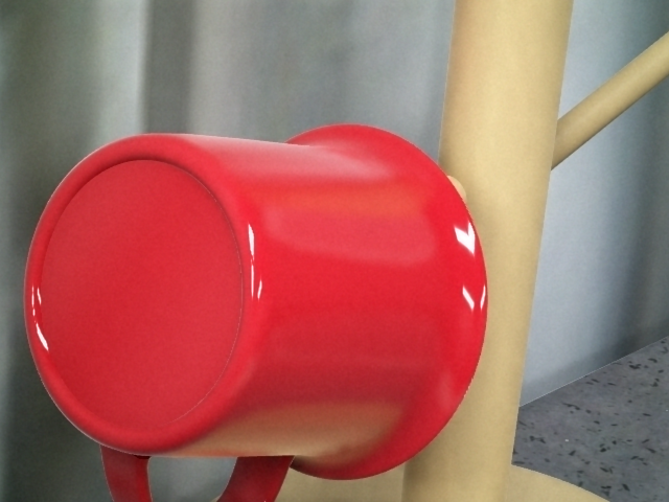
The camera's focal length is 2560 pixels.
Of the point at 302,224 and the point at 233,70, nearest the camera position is the point at 302,224.
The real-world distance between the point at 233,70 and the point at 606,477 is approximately 6.5 inches.
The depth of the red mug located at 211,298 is 19.2 inches.
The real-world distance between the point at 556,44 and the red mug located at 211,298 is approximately 4.0 inches.
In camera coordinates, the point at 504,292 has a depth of 22.2 inches.
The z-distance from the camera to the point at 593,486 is 27.7 inches.
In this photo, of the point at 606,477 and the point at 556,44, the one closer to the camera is the point at 556,44.
